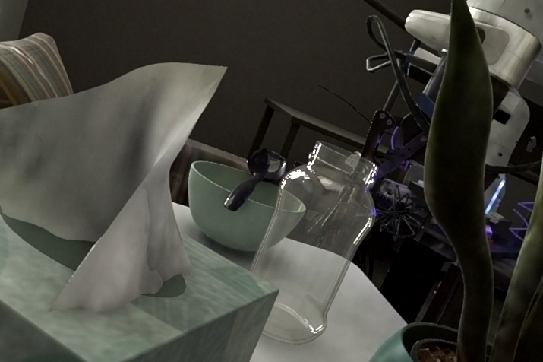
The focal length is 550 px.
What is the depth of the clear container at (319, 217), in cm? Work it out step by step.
Physical size ≈ 17.1 cm
Edge pixels: (269, 337), (348, 151)
Apparent size = sqrt((348 - 269)^2 + (337 - 151)^2) = 202 px
Depth = focal length * physical size / apparent size = 550 * 17.1 / 202 = 46.6 cm
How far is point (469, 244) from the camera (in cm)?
26.6
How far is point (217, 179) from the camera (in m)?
0.73
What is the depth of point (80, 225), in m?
0.20
